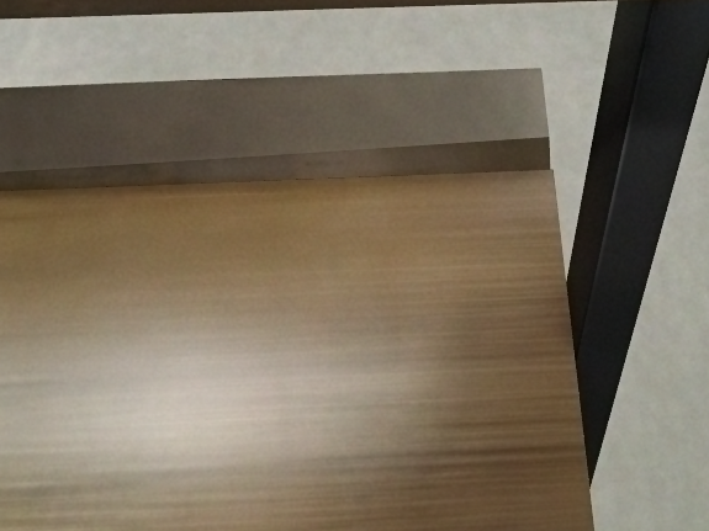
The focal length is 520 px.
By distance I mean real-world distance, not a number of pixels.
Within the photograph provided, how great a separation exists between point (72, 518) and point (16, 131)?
0.485 ft

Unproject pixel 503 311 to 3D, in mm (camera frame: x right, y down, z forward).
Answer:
(57, 17, 194)

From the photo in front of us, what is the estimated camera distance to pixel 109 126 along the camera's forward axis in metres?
0.21

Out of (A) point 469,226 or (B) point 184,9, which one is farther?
(A) point 469,226

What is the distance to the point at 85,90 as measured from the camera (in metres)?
0.21

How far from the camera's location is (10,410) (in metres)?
0.19

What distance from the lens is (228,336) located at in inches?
7.68

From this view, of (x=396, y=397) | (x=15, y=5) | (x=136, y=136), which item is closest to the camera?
(x=15, y=5)

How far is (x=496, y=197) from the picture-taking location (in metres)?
0.20

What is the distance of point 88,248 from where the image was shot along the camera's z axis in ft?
0.67

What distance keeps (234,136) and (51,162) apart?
0.236 ft

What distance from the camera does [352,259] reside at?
199mm

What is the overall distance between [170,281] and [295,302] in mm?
48

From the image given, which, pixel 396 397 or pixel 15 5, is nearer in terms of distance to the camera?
pixel 15 5

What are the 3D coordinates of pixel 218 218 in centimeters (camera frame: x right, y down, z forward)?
(-5.2, -1.8, 20.4)

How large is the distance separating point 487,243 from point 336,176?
0.214 feet

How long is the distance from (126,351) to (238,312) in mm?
43

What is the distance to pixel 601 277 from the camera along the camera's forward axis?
0.17 metres

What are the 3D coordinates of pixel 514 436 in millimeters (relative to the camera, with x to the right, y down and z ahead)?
(58, 62, 185)

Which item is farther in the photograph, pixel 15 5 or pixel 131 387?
pixel 131 387

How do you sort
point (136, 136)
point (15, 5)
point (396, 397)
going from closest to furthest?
1. point (15, 5)
2. point (396, 397)
3. point (136, 136)

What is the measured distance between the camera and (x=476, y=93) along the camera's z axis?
210mm

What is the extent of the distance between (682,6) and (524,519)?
166mm
